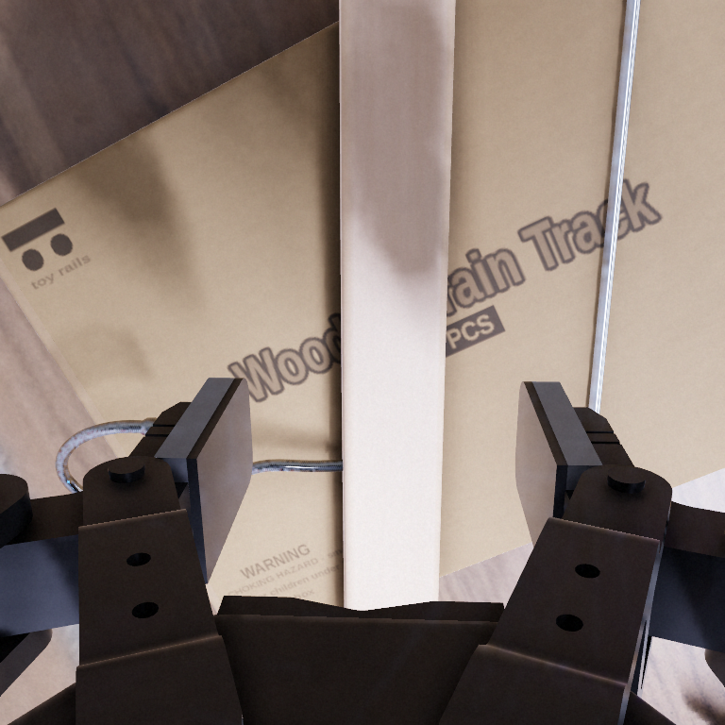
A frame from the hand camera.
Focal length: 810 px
the wooden bar seen at (400, 270) depth (from camera) = 19.0 centimetres
point (2, 530) depth from viewpoint = 10.5 centimetres
3D distance between point (2, 530) and the wooden bar seen at (400, 270) = 11.1 centimetres
point (378, 583) depth value = 21.9 centimetres
true distance point (617, 673) to point (213, 474) = 7.8 centimetres
measured depth of point (213, 474) = 13.1 centimetres
closer to camera (point (372, 688) vs point (663, 116)) = point (372, 688)
